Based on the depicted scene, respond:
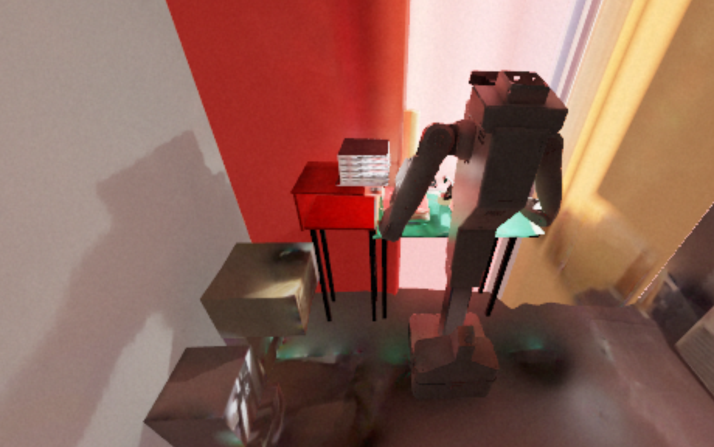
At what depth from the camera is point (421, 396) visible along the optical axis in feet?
5.558

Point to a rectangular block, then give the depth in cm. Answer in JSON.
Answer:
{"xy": [353, 148], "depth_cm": 152.9}

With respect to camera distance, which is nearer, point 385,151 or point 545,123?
point 545,123

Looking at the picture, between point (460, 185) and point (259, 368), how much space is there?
55.89 inches

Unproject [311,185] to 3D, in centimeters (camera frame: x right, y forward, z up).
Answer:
(-22.4, 158.5, 19.3)

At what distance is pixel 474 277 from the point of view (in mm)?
1418

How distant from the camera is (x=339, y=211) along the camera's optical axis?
179.5 centimetres

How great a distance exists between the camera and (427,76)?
162.0 centimetres

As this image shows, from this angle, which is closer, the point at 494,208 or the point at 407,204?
the point at 494,208

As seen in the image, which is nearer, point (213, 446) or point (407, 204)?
point (407, 204)

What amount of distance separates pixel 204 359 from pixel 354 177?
3.713 feet

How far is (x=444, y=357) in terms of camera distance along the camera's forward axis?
1526mm

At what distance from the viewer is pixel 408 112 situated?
1628 mm

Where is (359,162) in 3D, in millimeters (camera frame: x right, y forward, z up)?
(18, 1468, 298)

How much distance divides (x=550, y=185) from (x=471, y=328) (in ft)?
2.627

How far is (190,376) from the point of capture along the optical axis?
147.3 centimetres

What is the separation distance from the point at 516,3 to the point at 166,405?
2.410m

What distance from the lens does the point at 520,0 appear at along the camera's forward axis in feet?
4.402
